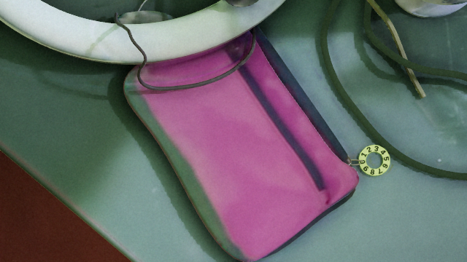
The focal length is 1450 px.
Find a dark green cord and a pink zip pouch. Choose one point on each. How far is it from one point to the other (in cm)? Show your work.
Dark green cord: at (324, 27), depth: about 102.7 cm
Pink zip pouch: at (234, 135), depth: about 100.1 cm
Difference across the image: about 9.9 cm
Depth difference = 102.7 - 100.1 = 2.6 cm
Straight-line distance = sqrt(difference across the image^2 + depth difference^2) = sqrt(9.9^2 + 2.6^2) = 10.2 cm
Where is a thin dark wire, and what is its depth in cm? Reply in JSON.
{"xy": [133, 18], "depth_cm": 102.7}
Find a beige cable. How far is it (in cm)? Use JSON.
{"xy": [376, 7], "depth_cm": 100.7}
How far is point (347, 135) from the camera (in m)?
1.019
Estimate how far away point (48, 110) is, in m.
1.025
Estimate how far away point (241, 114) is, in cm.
100.3
